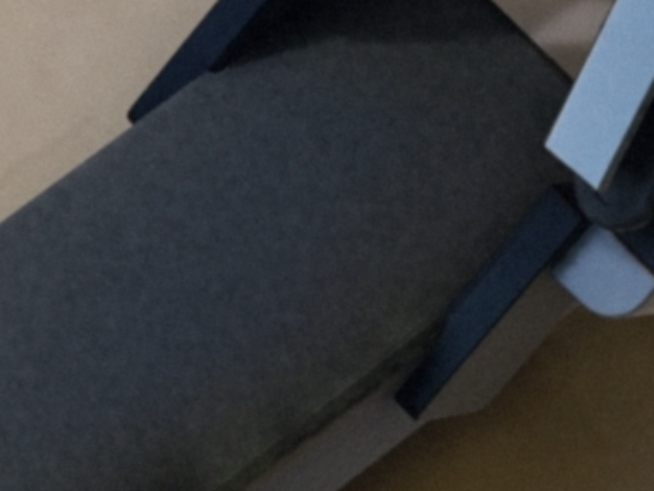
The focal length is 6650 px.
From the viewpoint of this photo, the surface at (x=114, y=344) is 86.2 centimeters away.
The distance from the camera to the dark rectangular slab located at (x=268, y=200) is 87.4 centimeters.
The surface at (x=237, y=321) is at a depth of 86.5 centimeters.
